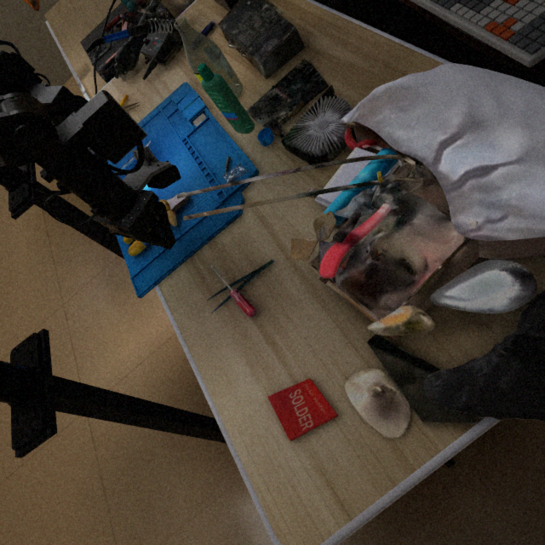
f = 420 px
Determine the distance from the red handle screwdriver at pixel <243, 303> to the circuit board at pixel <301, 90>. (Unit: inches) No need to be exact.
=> 16
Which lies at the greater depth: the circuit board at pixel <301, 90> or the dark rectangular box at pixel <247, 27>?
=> dark rectangular box
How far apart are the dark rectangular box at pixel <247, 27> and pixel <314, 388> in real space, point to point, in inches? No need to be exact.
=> 30
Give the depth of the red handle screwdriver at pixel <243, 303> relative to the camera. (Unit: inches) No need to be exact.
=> 23
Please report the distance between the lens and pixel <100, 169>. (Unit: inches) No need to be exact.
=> 22
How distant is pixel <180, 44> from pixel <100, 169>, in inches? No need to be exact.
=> 26
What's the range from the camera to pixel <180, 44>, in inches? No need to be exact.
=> 41
